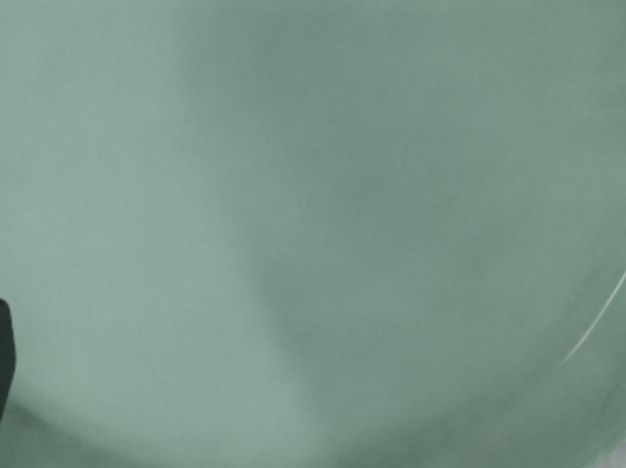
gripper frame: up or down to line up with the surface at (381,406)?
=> down
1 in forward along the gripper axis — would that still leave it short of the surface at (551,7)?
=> yes
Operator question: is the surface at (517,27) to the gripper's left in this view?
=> no
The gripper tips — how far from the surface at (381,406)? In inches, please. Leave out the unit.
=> 2.3
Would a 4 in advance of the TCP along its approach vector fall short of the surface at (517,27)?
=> no
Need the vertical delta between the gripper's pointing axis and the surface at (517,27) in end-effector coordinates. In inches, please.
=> up by 1.4
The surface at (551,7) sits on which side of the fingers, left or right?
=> right
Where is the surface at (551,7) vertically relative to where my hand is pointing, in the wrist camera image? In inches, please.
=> up by 1.6
